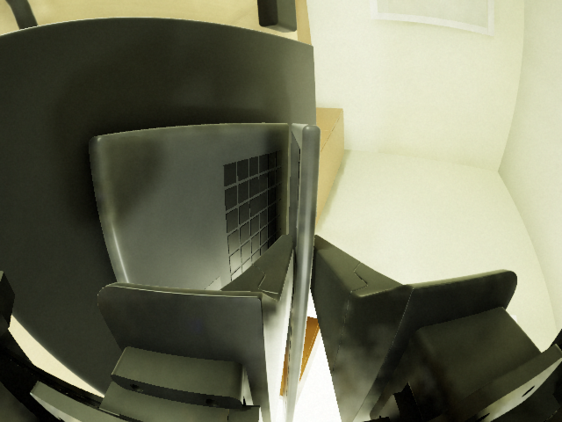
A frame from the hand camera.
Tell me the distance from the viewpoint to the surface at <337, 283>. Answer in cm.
The surface at <337, 283> sits about 6.3 centimetres away.

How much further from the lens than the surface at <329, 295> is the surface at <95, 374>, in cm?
The surface at <95, 374> is 2.7 centimetres farther back.

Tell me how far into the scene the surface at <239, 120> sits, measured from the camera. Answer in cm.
Its depth is about 21.3 centimetres.

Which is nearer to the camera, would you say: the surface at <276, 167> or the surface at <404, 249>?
That's the surface at <276, 167>.

